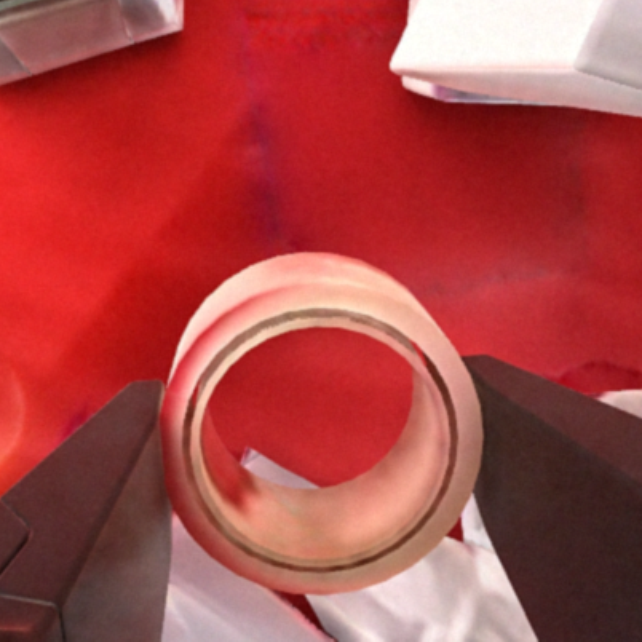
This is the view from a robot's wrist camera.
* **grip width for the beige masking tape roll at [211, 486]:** 4 cm
